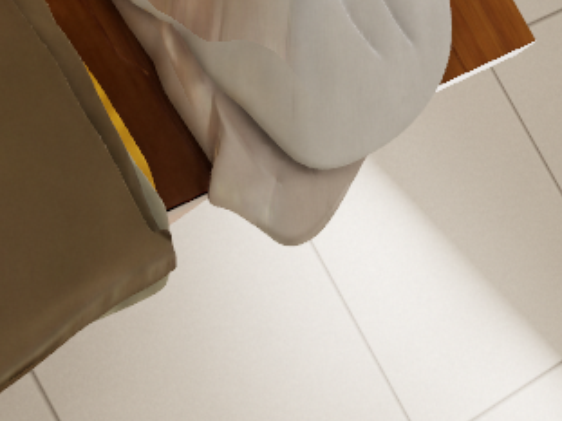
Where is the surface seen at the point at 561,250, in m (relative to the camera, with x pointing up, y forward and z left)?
(-0.057, 2.592, -0.401)

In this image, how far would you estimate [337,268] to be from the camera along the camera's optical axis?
237.1 centimetres

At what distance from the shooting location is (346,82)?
54.79 inches

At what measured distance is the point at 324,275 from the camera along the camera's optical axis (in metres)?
2.356

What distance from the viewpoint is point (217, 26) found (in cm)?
135.2

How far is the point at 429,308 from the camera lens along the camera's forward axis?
7.970 feet

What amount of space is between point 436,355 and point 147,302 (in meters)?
0.431

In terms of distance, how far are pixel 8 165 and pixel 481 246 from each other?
1387 mm

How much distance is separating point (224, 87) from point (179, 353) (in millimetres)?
880

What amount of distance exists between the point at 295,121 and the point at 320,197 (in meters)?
0.068

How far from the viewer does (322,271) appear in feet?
7.733

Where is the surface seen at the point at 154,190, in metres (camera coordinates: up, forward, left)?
(0.014, 1.286, 0.090)

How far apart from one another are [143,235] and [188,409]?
3.145 ft

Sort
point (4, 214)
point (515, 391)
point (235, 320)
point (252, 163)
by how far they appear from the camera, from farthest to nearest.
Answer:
point (515, 391), point (235, 320), point (252, 163), point (4, 214)

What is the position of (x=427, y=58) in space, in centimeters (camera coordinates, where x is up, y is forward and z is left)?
(12.4, 147.6, -12.0)

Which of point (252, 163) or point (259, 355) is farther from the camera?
point (259, 355)

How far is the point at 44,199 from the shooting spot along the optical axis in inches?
47.86

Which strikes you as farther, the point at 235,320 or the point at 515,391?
the point at 515,391

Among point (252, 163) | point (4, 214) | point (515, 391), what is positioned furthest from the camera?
point (515, 391)

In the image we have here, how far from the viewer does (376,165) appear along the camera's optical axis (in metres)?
2.467

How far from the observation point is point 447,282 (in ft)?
8.074

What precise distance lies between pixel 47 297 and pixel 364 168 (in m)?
1.288

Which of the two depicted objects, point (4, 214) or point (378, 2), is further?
point (378, 2)
